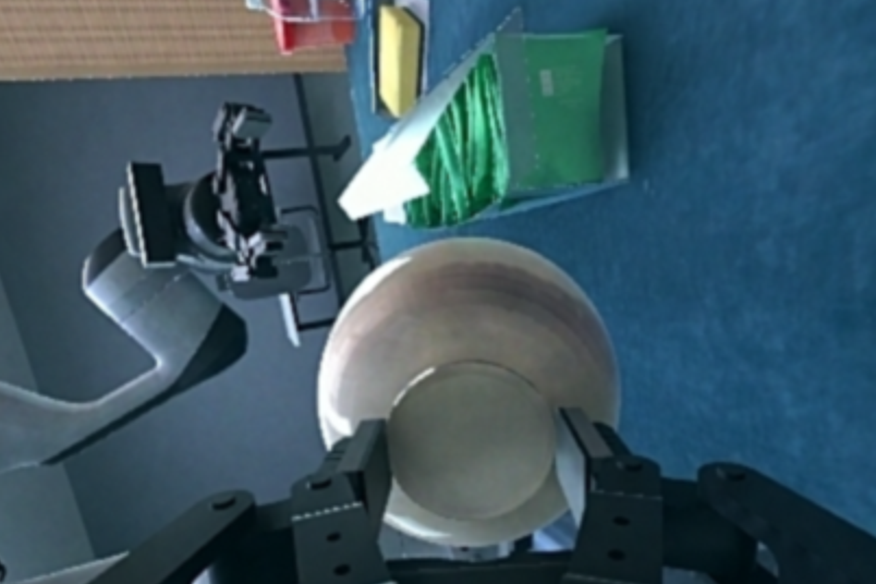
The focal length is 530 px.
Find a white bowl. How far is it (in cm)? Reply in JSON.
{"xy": [489, 338], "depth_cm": 15.2}
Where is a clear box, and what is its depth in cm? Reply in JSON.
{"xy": [556, 75], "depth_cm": 33.9}
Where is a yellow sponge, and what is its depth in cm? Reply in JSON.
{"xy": [395, 70], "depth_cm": 65.5}
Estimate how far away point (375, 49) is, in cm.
73.5
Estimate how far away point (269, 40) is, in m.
1.078
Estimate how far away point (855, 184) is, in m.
0.242
